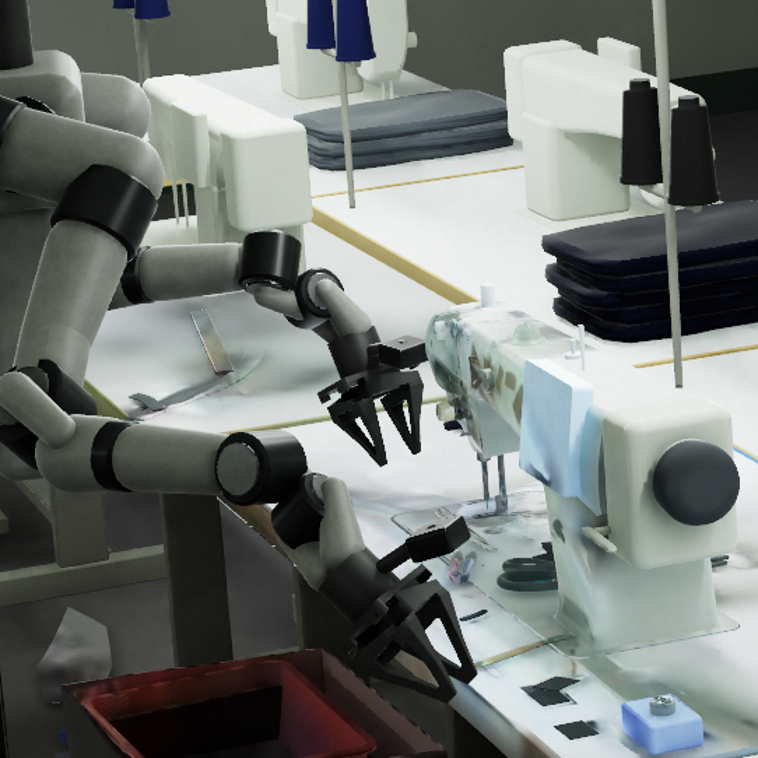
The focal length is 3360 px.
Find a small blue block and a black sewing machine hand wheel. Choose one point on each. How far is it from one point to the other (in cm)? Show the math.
Small blue block: pixel (676, 729), depth ≈ 290.2 cm
Black sewing machine hand wheel: pixel (701, 491), depth ≈ 302.7 cm
Gap in the image plane ≈ 20.3 cm
Depth gap = 302.7 - 290.2 = 12.5 cm
Total distance = √(gap in the image plane² + depth gap²) = √(20.3² + 12.5²) = 23.8 cm
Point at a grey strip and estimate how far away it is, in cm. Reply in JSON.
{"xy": [256, 355], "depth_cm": 431.9}
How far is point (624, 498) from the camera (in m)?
3.077
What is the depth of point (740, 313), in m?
4.268
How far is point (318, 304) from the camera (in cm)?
364.9
